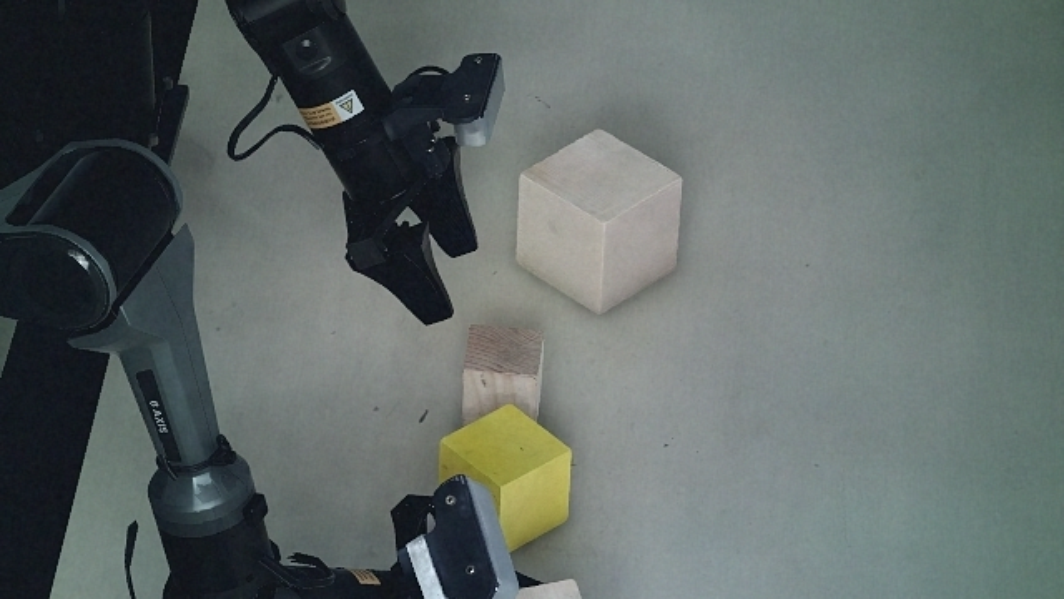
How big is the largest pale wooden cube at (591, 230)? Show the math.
Real size ≈ 11.1 cm
Endpoints: (557, 289), (639, 151)
Size in pixels = √((639 - 557)² + (289 - 151)²) = 161 px
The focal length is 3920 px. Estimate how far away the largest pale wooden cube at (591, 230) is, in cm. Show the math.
Distance from the camera = focal length · real size / size in pixels = 3920 · 11.1 / 161 = 270.3 cm
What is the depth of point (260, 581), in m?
2.141
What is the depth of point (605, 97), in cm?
289.8
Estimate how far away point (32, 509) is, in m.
3.650
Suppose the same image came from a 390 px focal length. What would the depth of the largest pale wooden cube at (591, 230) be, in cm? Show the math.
Distance from the camera = focal length · real size / size in pixels = 390 · 11.1 / 161 = 26.9 cm
